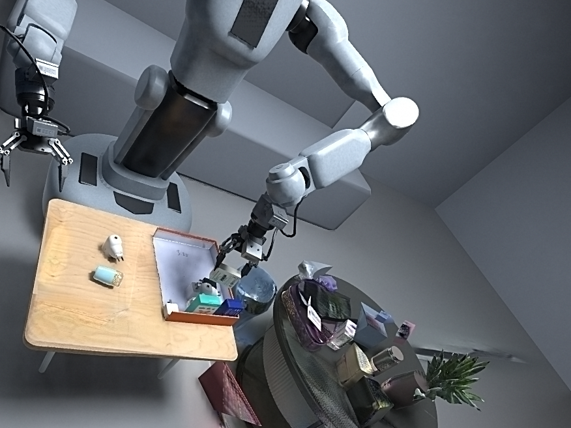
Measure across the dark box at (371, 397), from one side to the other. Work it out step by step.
Real size ≈ 10.3 cm
Edges: (354, 410), (382, 390)
Apparent size = √((382 - 354)² + (410 - 390)²) = 34 px
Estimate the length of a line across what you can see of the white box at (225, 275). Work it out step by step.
Real size ≈ 7.6 cm
Edges: (212, 269), (237, 281)
Apparent size = √((237 - 212)² + (281 - 269)²) = 28 px
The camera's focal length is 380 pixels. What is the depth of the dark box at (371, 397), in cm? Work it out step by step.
Distance = focal length × real size / apparent size = 380 × 10.3 / 34 = 115.1 cm
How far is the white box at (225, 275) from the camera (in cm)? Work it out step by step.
Distance = focal length × real size / apparent size = 380 × 7.6 / 28 = 103.1 cm
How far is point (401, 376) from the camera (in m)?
1.206
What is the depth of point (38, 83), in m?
0.785
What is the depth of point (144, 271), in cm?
110.7
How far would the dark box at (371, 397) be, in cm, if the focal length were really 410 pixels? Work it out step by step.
Distance = focal length × real size / apparent size = 410 × 10.3 / 34 = 124.2 cm
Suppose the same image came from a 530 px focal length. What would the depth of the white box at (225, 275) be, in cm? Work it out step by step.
Distance = focal length × real size / apparent size = 530 × 7.6 / 28 = 143.9 cm
